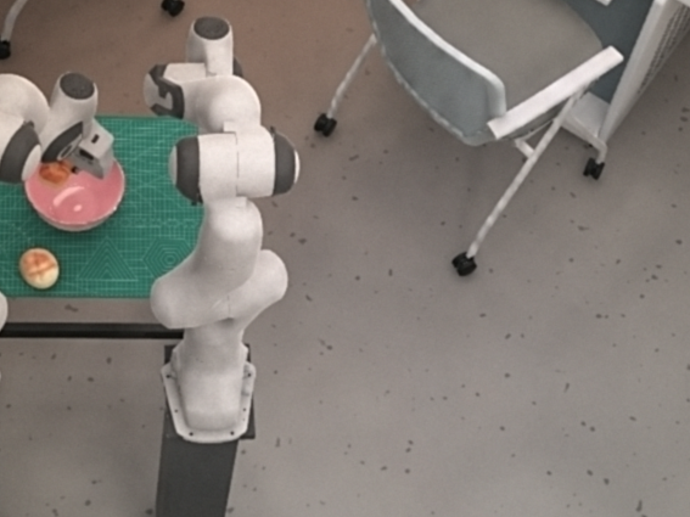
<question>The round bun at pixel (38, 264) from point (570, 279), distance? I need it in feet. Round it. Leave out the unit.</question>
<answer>5</answer>
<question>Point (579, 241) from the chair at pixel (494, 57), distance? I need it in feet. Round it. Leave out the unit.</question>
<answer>2</answer>
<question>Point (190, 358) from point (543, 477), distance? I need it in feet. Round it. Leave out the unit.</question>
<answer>4</answer>
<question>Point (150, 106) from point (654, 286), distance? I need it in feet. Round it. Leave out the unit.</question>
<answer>6</answer>
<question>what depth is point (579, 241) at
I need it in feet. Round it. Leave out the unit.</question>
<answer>17</answer>
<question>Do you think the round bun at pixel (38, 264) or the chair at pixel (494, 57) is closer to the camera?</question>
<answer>round bun</answer>
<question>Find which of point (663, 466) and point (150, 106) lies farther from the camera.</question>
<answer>point (663, 466)</answer>
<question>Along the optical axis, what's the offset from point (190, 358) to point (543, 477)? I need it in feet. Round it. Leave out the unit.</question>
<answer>3</answer>
